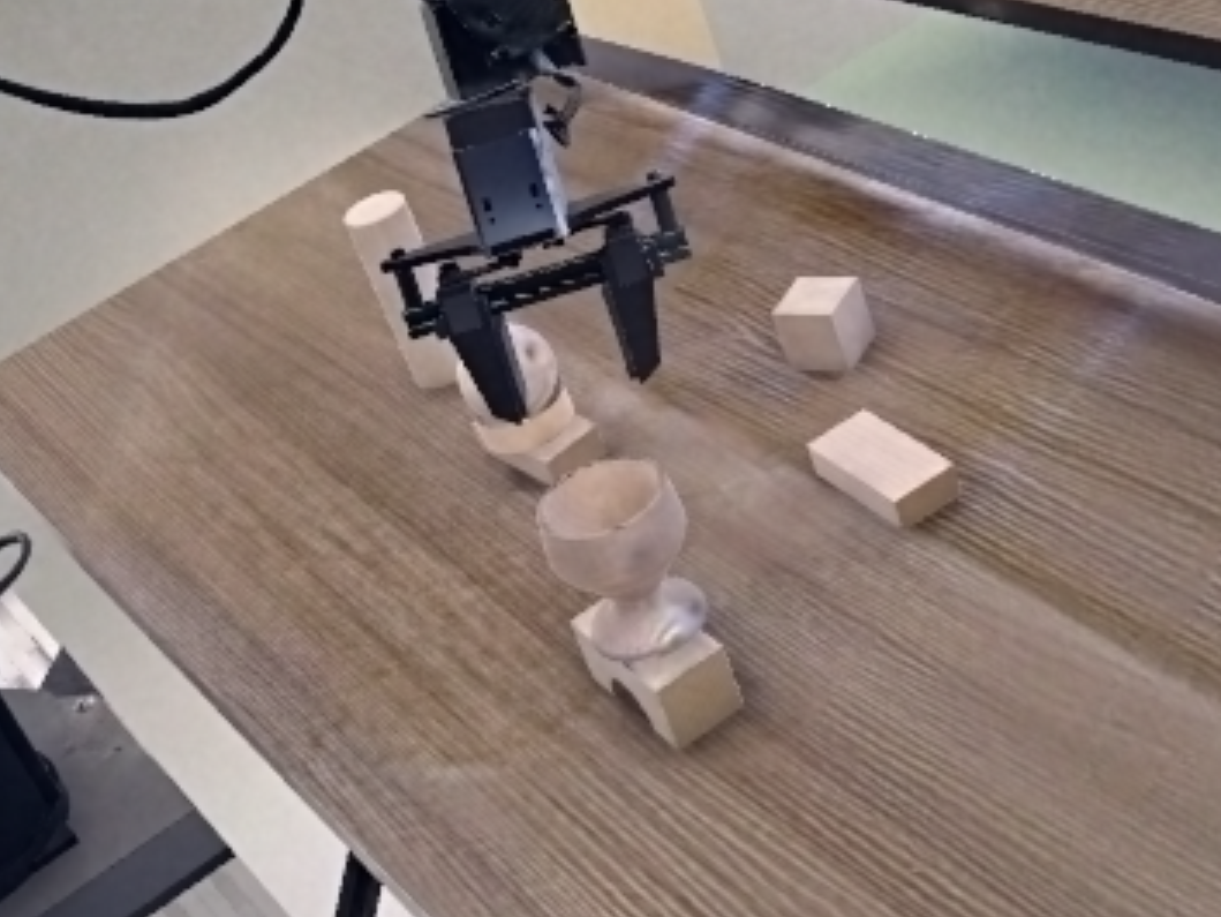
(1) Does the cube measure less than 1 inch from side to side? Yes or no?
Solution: No.
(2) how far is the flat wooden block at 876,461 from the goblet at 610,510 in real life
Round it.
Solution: 5 inches.
